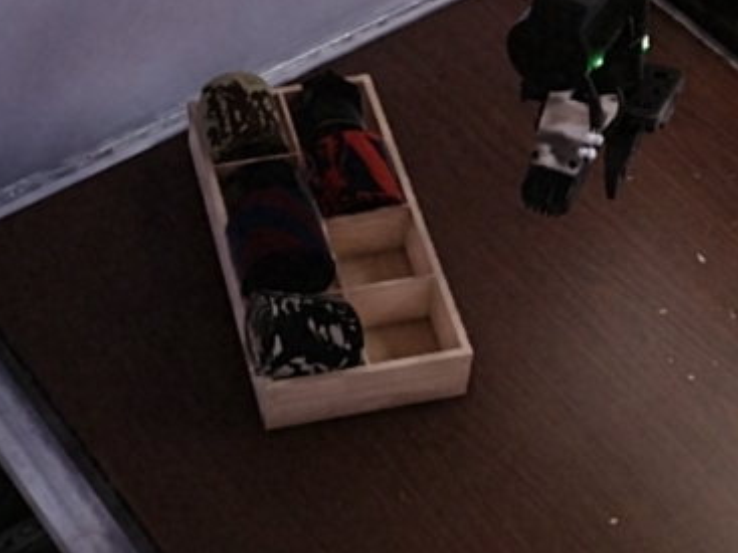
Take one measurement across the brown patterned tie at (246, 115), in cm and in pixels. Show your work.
Real size: about 6.5 cm
Edge pixels: (201, 127), (277, 108)
Apparent size = sqrt((277 - 201)^2 + (127 - 108)^2) = 78 px
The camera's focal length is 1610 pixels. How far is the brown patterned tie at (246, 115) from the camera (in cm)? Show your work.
Distance from the camera = focal length * real size / apparent size = 1610 * 6.5 / 78 = 134.2 cm
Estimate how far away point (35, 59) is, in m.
1.37
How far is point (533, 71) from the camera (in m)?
1.05
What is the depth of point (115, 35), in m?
1.41
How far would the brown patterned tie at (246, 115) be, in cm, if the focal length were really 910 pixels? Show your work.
Distance from the camera = focal length * real size / apparent size = 910 * 6.5 / 78 = 75.8 cm
